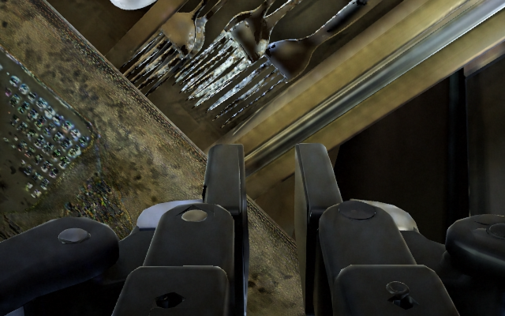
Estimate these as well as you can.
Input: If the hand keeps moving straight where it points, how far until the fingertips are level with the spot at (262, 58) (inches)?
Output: 9 inches
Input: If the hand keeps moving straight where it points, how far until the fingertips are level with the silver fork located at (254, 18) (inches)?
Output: 9 inches
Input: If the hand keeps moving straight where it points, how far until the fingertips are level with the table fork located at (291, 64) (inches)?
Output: 9 inches
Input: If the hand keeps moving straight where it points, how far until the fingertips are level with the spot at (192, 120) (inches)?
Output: 10 inches
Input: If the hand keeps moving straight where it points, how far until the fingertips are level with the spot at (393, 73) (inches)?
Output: 7 inches
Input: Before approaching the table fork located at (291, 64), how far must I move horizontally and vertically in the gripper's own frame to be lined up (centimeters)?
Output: Right 2 centimeters; down 2 centimeters
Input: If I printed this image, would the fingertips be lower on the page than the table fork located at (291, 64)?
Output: Yes
